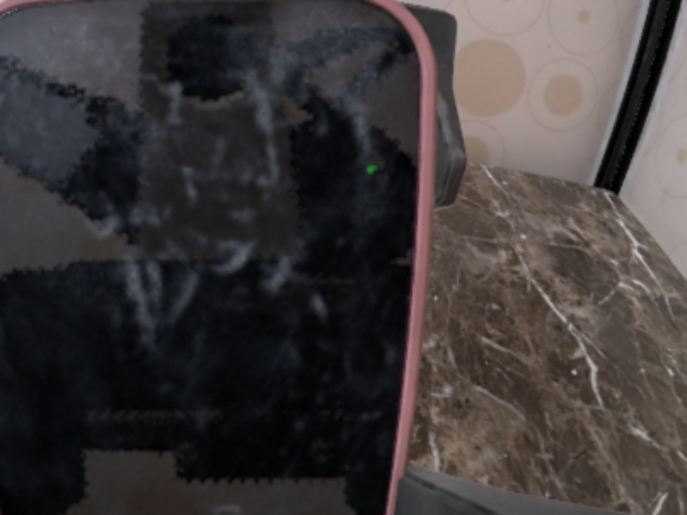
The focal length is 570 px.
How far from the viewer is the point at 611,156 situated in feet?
2.454

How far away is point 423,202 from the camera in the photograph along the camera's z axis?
83 mm

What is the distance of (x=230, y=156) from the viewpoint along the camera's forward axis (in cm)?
7.9

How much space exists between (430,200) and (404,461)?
41mm

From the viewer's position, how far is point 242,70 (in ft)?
0.254

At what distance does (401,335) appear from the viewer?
0.086 metres

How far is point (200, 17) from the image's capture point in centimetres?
7.6

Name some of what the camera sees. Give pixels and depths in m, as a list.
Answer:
- black phone [155,364]: 0.081 m
- pink phone case [404,14]: 0.079 m

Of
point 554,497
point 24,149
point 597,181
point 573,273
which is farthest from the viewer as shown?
point 597,181

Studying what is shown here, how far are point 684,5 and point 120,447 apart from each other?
0.804 m

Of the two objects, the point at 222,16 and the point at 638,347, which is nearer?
the point at 222,16

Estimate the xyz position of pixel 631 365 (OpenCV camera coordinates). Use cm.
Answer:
(23.6, 7.8, 41.5)

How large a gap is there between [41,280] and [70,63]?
0.108 feet

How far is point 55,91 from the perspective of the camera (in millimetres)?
73

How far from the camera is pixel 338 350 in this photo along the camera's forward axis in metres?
0.085

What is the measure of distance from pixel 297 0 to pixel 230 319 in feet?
0.158

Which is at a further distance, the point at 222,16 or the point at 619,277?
the point at 619,277

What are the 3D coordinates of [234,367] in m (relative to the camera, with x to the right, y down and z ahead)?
(-0.016, 0.016, 0.083)
